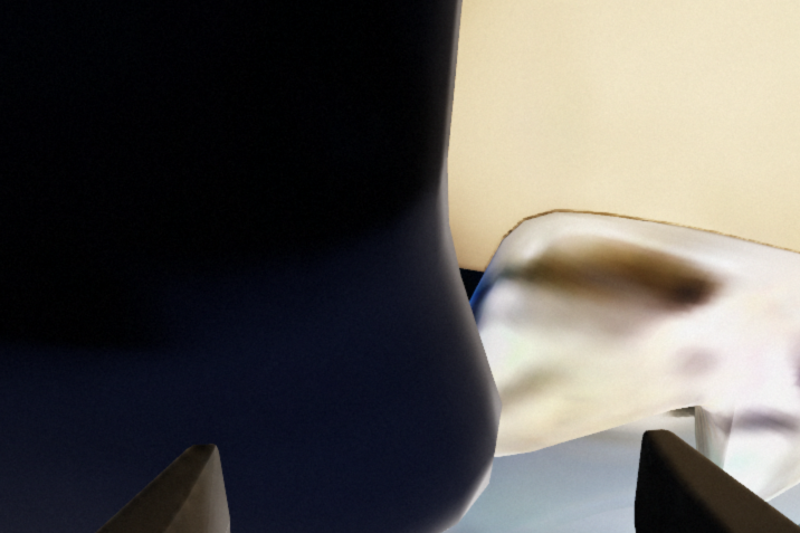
Of pixel (53, 396) and pixel (781, 7), the fingers are closer to pixel (53, 396).
The fingertips will meet pixel (210, 306) after a gripper-frame move of 1.1 in left, 0.4 in up and 0.8 in forward.
